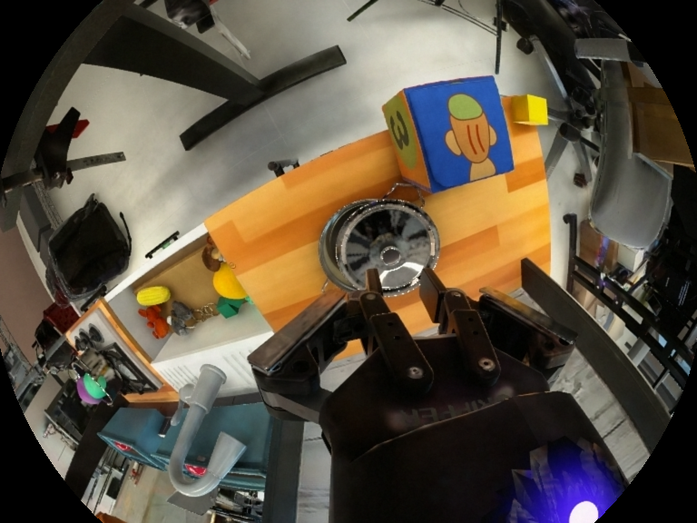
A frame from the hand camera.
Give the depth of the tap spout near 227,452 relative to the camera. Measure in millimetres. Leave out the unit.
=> 197
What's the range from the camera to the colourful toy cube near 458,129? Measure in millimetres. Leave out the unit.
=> 136
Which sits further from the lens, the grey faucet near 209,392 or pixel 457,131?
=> grey faucet near 209,392
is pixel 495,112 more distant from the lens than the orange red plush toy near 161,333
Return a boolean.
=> False
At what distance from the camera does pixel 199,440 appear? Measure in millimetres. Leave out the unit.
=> 253
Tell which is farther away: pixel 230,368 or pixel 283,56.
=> pixel 283,56
